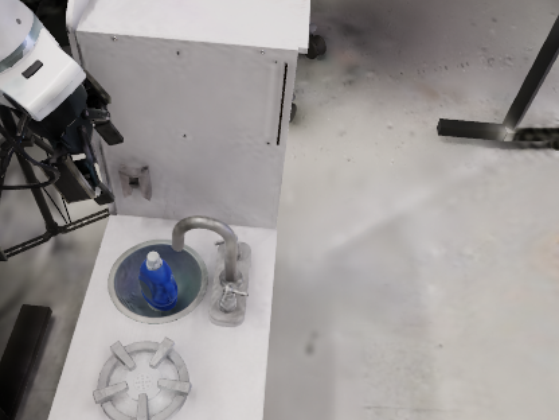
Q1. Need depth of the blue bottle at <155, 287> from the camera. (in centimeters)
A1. 95.0 cm

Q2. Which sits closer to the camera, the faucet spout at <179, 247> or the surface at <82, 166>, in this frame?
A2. The surface at <82, 166>

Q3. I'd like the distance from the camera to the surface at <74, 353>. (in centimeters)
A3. 88.5 cm

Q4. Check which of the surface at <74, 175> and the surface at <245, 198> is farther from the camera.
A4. The surface at <245, 198>

